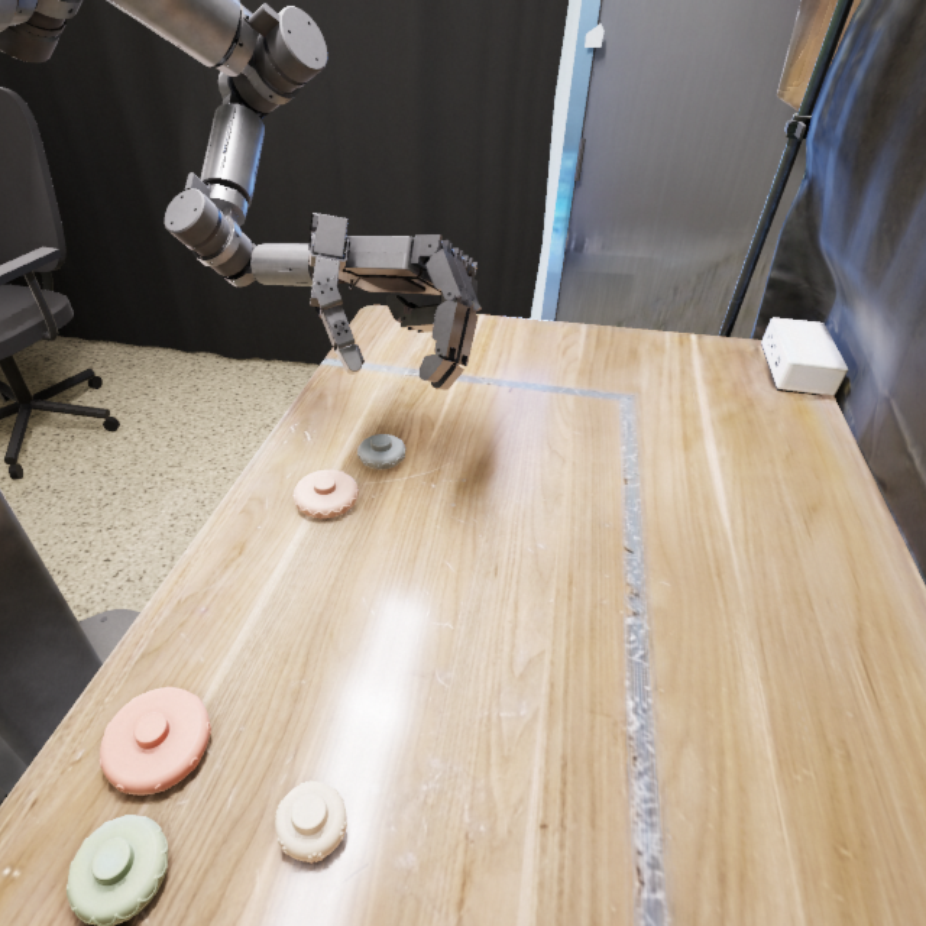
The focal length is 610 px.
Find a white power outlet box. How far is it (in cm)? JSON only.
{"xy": [812, 353], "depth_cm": 84.4}
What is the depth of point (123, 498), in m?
2.06
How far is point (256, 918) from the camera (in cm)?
40.9
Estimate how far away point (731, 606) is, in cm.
58.4
